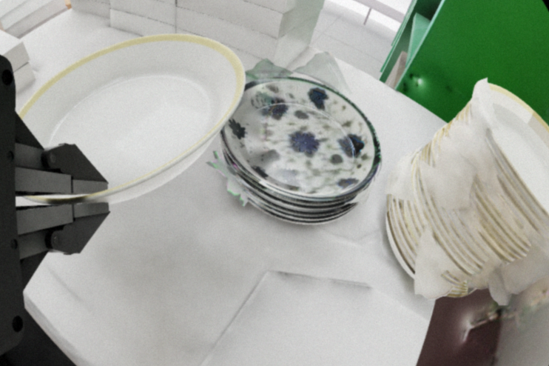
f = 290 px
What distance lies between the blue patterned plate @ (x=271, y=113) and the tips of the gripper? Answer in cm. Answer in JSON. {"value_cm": 25.8}
